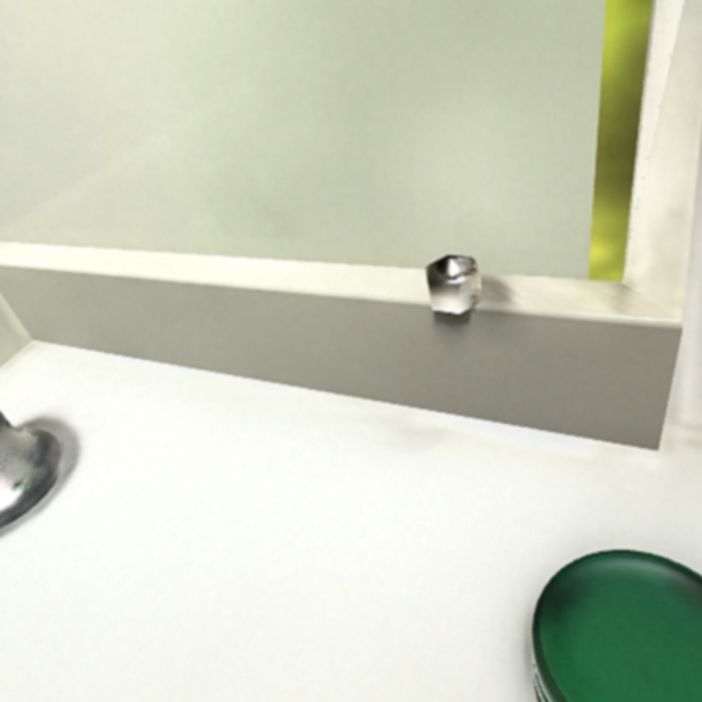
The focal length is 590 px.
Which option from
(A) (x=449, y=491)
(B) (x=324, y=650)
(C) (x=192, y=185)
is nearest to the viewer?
(B) (x=324, y=650)

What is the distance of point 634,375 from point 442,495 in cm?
5.5

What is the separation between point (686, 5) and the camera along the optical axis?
29.8cm

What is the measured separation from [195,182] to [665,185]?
13.6 cm

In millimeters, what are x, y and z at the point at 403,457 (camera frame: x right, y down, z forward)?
(15, 30, 164)

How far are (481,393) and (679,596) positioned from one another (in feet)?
0.235

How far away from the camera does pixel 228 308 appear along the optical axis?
18.4 centimetres

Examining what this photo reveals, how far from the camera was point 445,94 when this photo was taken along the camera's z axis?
128 mm

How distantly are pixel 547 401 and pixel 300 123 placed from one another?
9.5 cm

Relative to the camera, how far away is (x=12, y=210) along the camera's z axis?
0.223 m

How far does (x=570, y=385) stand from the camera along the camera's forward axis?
0.147m

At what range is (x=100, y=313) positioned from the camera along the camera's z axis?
0.218 meters

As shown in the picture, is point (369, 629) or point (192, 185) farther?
point (192, 185)

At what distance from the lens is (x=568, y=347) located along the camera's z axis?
0.140 meters

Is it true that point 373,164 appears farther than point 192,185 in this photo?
No

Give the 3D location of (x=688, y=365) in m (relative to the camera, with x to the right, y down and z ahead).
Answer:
(0.097, 0.004, 0.169)

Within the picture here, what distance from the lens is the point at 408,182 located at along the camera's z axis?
14.5 centimetres

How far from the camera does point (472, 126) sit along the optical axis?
130mm

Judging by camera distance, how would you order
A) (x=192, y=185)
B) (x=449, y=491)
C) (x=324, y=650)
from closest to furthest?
(x=324, y=650)
(x=449, y=491)
(x=192, y=185)

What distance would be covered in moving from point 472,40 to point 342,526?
0.115 metres

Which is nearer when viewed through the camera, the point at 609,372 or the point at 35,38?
the point at 609,372

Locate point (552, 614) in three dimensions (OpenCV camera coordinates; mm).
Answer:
(35, 46, 102)

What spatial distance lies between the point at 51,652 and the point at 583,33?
177 millimetres
